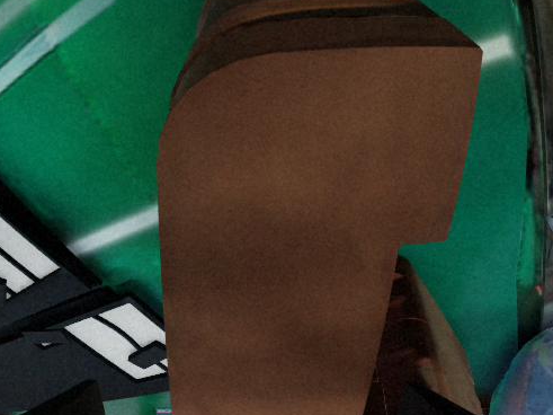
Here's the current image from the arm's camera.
### If I'm looking through this camera, how far away is the wooden block at (x=364, y=126)?
Options: 20.0 cm | 3.5 cm | 11.2 cm | 6.2 cm
6.2 cm

### Say whether point (x=407, y=266) sits closer to the lens than point (x=234, y=173) does.
Options: No | Yes
No

### distance from camera to point (x=169, y=248)?
Options: 16.9 cm | 80.4 cm | 36.8 cm | 7.7 cm
7.7 cm

### Between point (x=268, y=194) and the wooden block at (x=364, y=126), how far is it in centimetres?
1.9 cm

### depth of point (x=365, y=167)
Options: 3.2 cm | 1.6 cm | 13.9 cm | 6.7 cm
6.7 cm

### how far away is point (x=268, y=194) from the camera in this shot
Options: 13.8 cm | 7.0 cm
7.0 cm

### Along the viewing direction, how far away is point (x=409, y=135)?
Options: 6.3 cm | 3.6 cm | 11.3 cm
6.3 cm

### Give the depth of point (x=404, y=170) relative to the camera.
Options: 6.7 cm | 23.5 cm | 3.6 cm | 12.6 cm
6.7 cm

